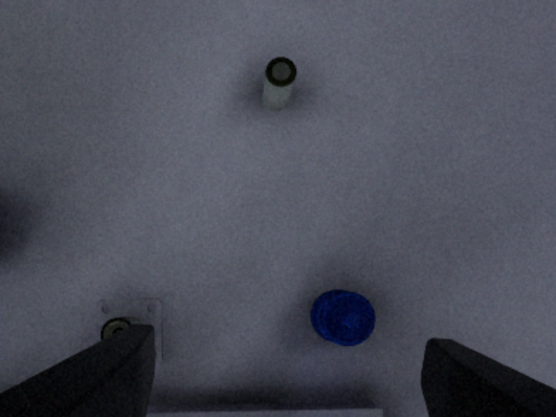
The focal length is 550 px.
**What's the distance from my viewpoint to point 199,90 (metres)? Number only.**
0.16

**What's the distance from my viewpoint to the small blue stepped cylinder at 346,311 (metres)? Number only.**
0.14

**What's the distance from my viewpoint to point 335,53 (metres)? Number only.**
0.16

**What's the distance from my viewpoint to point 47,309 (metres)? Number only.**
0.15

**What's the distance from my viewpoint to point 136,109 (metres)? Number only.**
0.16

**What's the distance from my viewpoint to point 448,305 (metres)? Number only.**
0.15

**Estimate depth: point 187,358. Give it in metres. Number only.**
0.15

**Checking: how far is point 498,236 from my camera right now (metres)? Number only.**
0.16

